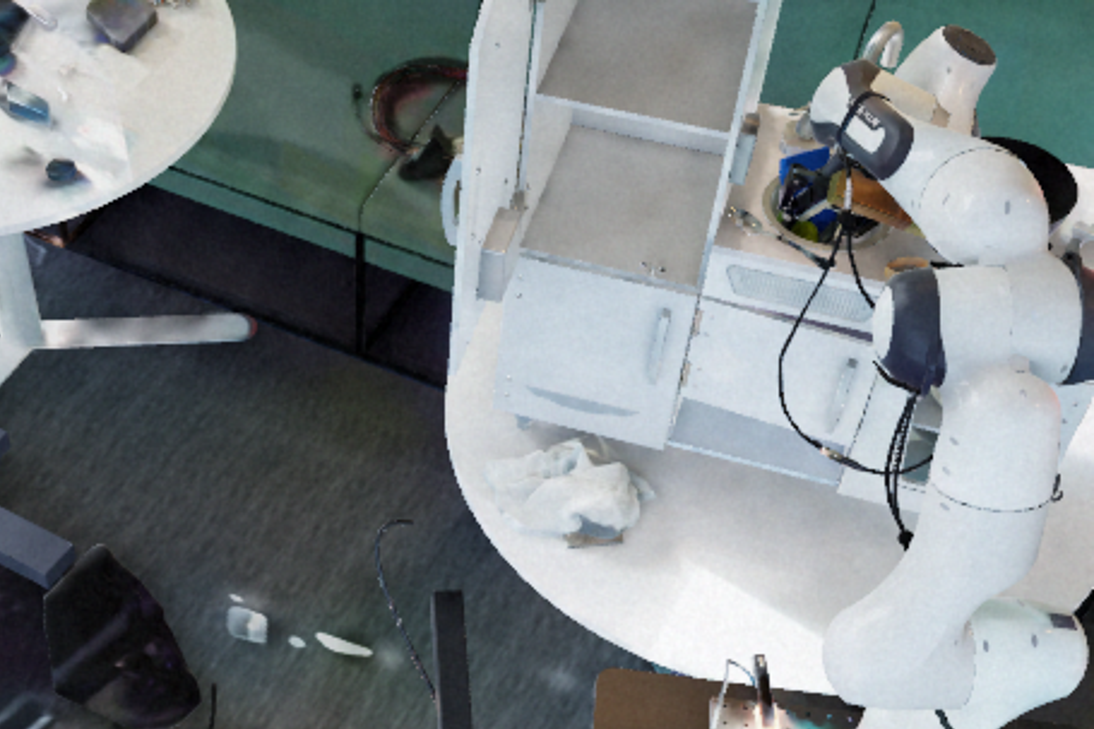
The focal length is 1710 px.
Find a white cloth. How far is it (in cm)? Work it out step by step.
Pixel: (607, 508)
Opposite edges: (495, 490), (653, 490)
Span in the image = 653 - 495 = 158 px
Actual span ≈ 22.6 cm
Distance = focal length × actual span / span in the image = 1710 × 22.6 / 158 = 244.6 cm
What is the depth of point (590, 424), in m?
2.444
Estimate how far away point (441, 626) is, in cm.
163.6
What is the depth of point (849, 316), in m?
2.143
